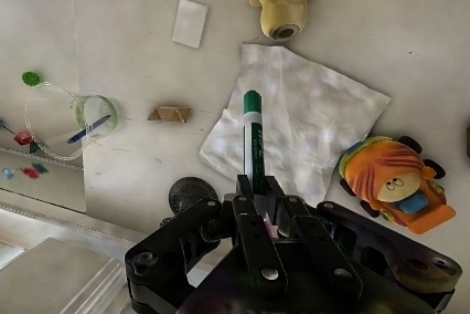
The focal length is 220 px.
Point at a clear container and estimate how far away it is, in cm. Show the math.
Pixel: (45, 119)
Edge pixels: (63, 159), (79, 93)
Apparent size = √((79 − 63)² + (159 − 93)²) = 68 px
Real size ≈ 8.9 cm
Depth = focal length × real size / apparent size = 220 × 8.9 / 68 = 28.8 cm
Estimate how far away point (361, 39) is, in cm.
26.5
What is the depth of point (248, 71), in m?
0.304
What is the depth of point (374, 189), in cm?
26.0
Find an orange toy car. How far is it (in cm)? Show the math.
Pixel: (416, 206)
Edge pixels: (368, 214), (424, 159)
Apparent size = √((424 − 368)² + (214 − 159)²) = 78 px
Real size ≈ 9.5 cm
Depth = focal length × real size / apparent size = 220 × 9.5 / 78 = 26.8 cm
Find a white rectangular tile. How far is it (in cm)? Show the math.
Pixel: (192, 30)
Edge pixels: (175, 20), (202, 26)
Apparent size = √((202 − 175)² + (26 − 20)²) = 28 px
Real size ≈ 4.0 cm
Depth = focal length × real size / apparent size = 220 × 4.0 / 28 = 31.4 cm
